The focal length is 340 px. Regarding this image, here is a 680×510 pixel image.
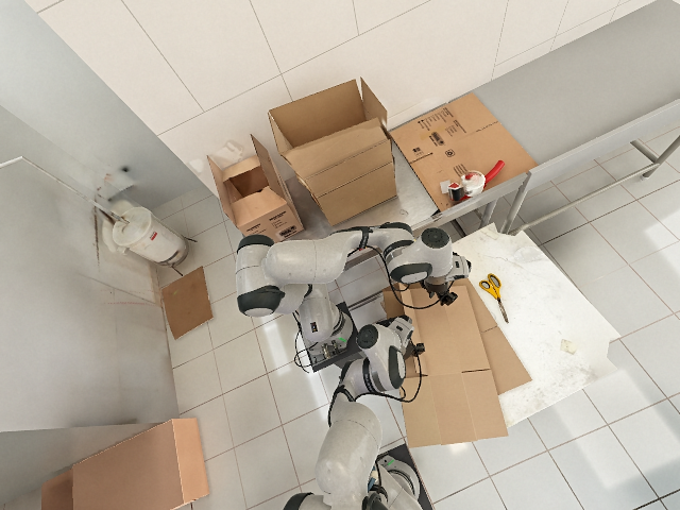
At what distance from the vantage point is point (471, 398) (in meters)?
1.197

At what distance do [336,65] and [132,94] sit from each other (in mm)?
739

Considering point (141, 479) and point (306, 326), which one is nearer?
point (306, 326)

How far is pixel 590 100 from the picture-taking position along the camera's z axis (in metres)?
1.533

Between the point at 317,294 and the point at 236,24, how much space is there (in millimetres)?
907

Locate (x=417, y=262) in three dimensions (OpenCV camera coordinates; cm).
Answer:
(19.8, 2.1, 86.3)

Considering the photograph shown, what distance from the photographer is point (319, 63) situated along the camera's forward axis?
128.6 centimetres

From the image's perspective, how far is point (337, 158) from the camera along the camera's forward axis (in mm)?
1218

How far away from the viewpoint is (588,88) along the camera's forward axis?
5.119 feet

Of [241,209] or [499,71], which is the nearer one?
[241,209]

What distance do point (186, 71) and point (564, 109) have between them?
5.264 ft

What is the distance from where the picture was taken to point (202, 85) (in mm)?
1190

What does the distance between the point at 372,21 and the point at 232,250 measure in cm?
188.9

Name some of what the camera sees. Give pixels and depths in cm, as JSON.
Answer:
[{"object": "flat brown cardboard", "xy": [503, 359], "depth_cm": 126.3}, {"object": "yellow handled scissors", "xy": [495, 293], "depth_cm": 136.9}, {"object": "printed open box", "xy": [259, 186], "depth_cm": 167.2}]

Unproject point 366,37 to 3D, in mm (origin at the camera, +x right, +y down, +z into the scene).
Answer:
(99, -824, 1273)

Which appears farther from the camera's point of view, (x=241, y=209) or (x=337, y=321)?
(x=241, y=209)

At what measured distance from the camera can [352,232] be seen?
0.898 meters

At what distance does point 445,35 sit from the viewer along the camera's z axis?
1.396 meters
